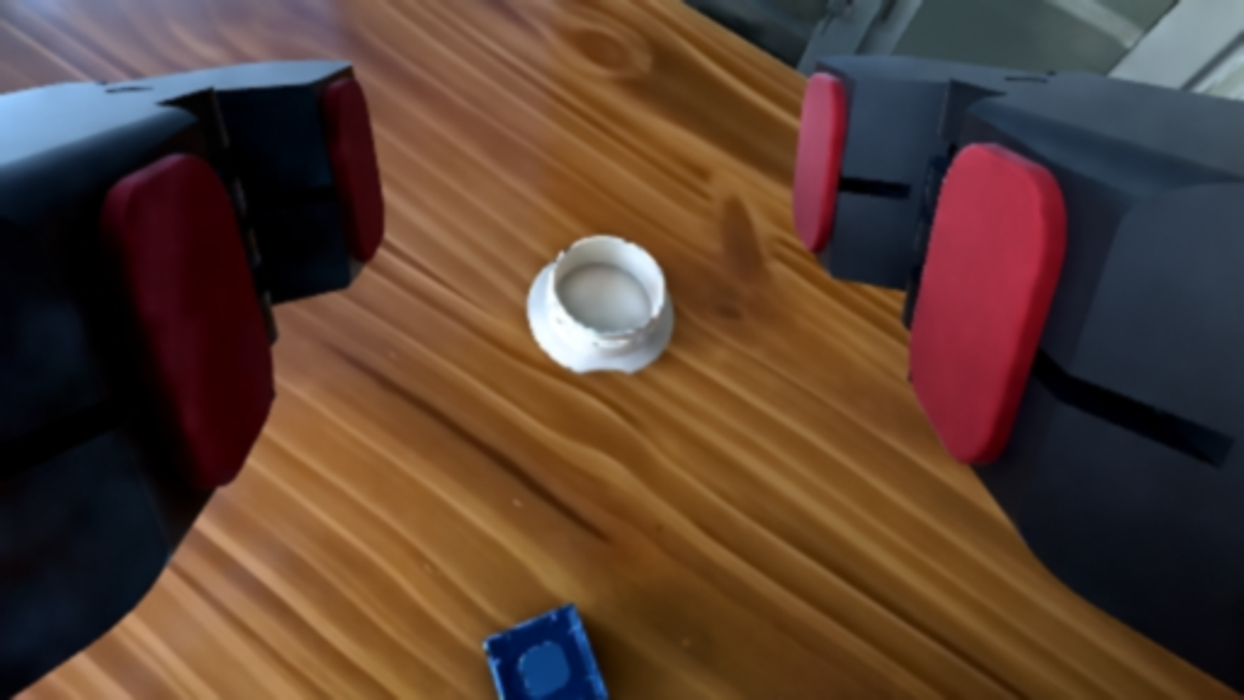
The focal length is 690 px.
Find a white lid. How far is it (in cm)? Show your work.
Position in the image: (598, 292)
Edge pixels: (527, 305), (673, 305)
Apparent size = 673 - 527 = 146 px
Actual size ≈ 6.8 cm
Distance from the camera = focal length · actual size / apparent size = 690 · 6.8 / 146 = 32.1 cm
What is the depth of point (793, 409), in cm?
31.0
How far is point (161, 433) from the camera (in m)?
0.068
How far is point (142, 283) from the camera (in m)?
0.062
